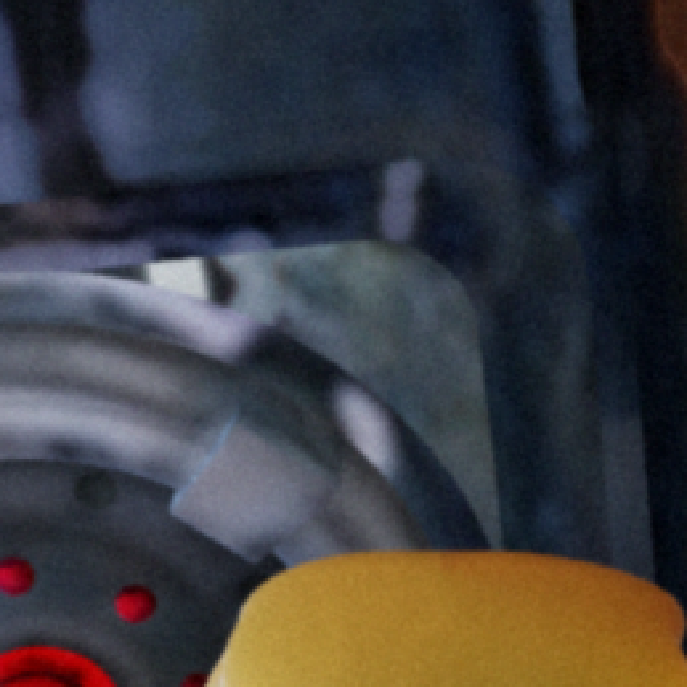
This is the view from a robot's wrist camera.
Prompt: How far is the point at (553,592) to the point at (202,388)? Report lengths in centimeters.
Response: 5.1cm

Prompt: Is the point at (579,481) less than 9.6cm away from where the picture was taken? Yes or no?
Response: no

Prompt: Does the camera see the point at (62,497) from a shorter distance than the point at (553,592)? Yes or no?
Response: no

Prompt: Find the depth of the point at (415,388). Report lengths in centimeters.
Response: 14.1cm

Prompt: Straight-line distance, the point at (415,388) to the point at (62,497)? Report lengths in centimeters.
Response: 3.5cm

